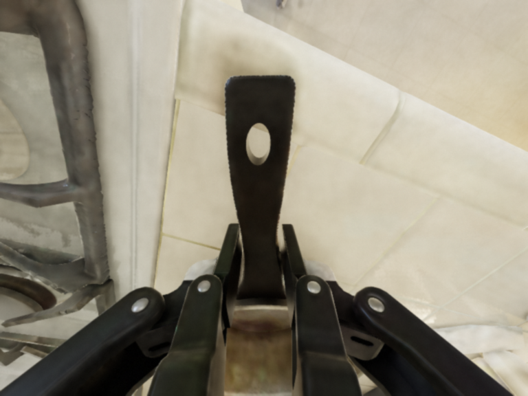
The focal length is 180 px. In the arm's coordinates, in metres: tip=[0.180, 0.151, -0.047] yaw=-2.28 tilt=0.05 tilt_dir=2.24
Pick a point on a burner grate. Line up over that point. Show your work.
Burner grate: at (64, 53)
Spot straight below the gripper: (262, 208)
Gap right in the image: about -0.098 m
Gap up in the image: about 0.094 m
Image right, in the arm's axes = (cos(yaw), sin(yaw)) = (cos(-2.28), sin(-2.28)) = (-0.651, -0.759)
Image up, in the arm's axes = (-sin(yaw), cos(yaw)) = (0.759, -0.651)
Move = gap right * image right + gap up * image up = -0.098 * (-0.651, -0.759) + 0.094 * (0.759, -0.651) = (0.135, 0.013) m
Target = tip + move = (0.180, 0.151) + (0.135, 0.013) = (0.315, 0.164) m
Distance to move = sqrt(0.135^2 + 0.013^2) = 0.136 m
Lined up to begin with (within 0.02 m)? 0.136 >= 0.02, so no
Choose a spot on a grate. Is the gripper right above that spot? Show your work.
Grate: at (108, 300)
Spot straight below the gripper: (262, 208)
Gap right in the image: about -0.172 m
Gap up in the image: about -0.121 m
Image right, in the arm's axes = (cos(yaw), sin(yaw)) = (cos(-2.28), sin(-2.28)) = (-0.651, -0.759)
Image up, in the arm's axes = (-sin(yaw), cos(yaw)) = (0.759, -0.651)
Move = gap right * image right + gap up * image up = -0.172 * (-0.651, -0.759) + (-0.121) * (0.759, -0.651) = (0.020, 0.209) m
Target = tip + move = (0.180, 0.151) + (0.020, 0.209) = (0.200, 0.360) m
Distance to move = sqrt(0.020^2 + 0.209^2) = 0.210 m
Lined up (within 0.02 m)? 0.210 >= 0.02, so no
